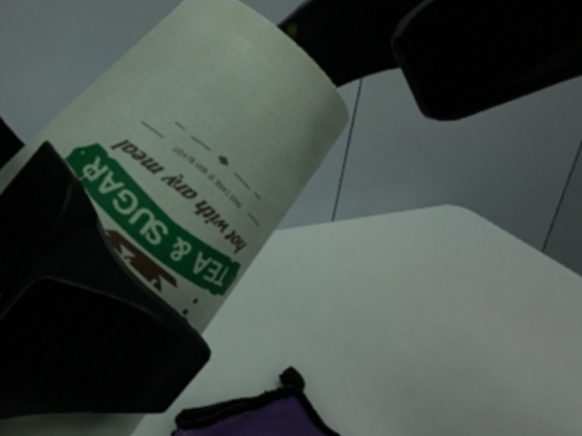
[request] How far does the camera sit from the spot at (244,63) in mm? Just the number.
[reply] 158
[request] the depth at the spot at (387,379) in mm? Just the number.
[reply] 585
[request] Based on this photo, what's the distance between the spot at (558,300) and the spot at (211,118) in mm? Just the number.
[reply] 674
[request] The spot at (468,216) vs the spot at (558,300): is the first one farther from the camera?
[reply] Yes.
